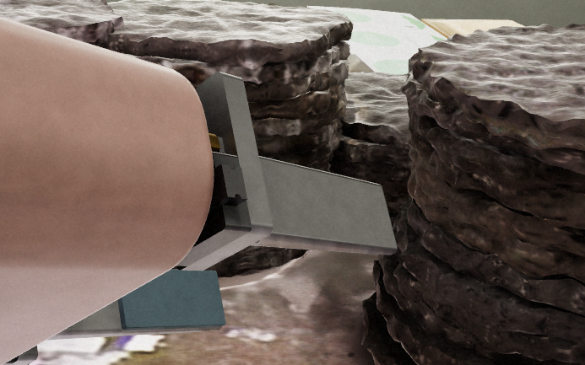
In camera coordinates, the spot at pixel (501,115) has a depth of 29.3 centimeters.
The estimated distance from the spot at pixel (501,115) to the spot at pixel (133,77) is 19.2 centimeters.
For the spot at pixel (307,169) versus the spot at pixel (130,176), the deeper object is the spot at pixel (307,169).
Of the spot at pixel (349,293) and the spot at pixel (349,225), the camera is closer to the spot at pixel (349,225).
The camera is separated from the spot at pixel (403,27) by 115.0 centimeters.
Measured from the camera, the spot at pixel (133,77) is 13.8 centimeters away.
